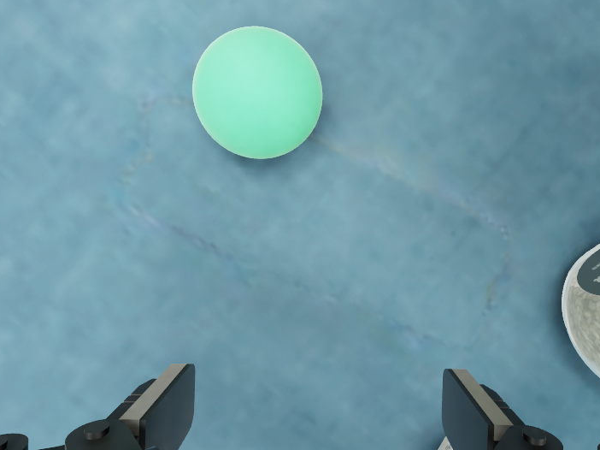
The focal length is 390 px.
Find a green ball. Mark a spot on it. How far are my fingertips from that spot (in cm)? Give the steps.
Where the fingertips would meet: at (319, 385), depth: about 14.1 cm
Green ball: at (272, 79), depth: about 16.9 cm
Forward = object depth - fingertip depth = 16.9 - 14.1 = 2.8 cm
Right of the fingertips: about -2.2 cm
Down from the fingertips: about -11.8 cm
Distance = sqrt(forward^2 + right^2 + down^2) = sqrt(2.8^2 + (-2.2)^2 + (-11.8)^2) = 12.3 cm
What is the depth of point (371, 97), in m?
0.234
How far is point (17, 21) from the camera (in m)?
0.222
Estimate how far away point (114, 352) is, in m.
0.226
